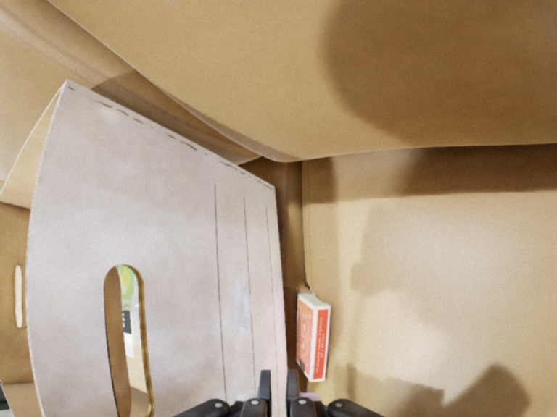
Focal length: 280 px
How far is it from the surface at (521, 106) over to the surface at (405, 32)?
Around 8.8 cm.
Give me the depth of the surface at (468, 216).
Around 20.5 cm.
Compute the norm of the vector from the surface at (340, 384) to the surface at (56, 208).
Around 29.7 cm.
